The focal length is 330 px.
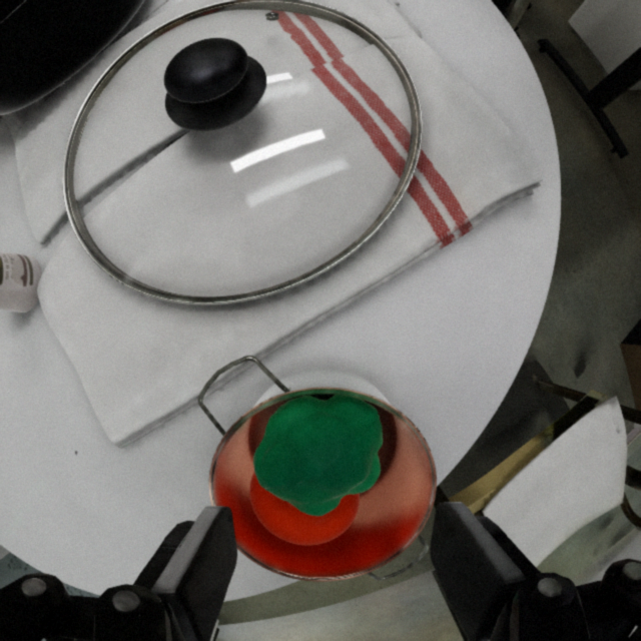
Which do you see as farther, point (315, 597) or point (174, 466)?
point (315, 597)

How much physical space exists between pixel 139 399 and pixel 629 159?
181.7 cm

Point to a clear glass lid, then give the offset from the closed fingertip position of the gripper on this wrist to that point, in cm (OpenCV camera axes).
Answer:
[265, 172], offset (-3.1, -13.4, 6.9)

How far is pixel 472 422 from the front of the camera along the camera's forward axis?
0.612 feet

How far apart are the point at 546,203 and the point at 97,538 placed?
1.391 ft

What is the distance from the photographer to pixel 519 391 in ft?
2.927

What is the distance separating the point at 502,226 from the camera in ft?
0.614

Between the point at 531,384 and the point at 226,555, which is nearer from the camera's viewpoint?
the point at 226,555

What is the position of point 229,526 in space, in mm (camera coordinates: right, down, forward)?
(-24, 56, 76)

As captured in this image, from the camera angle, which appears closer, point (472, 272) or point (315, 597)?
point (472, 272)

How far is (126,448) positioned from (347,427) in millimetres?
162

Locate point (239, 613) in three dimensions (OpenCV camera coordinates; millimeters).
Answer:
(-305, 1107, 887)

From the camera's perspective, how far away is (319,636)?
0.890 metres

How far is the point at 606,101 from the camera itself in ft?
2.383

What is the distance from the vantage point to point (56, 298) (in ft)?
0.580

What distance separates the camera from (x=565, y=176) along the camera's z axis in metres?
0.892

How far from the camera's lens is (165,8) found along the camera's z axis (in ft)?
0.591

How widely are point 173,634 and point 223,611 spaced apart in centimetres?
139.6
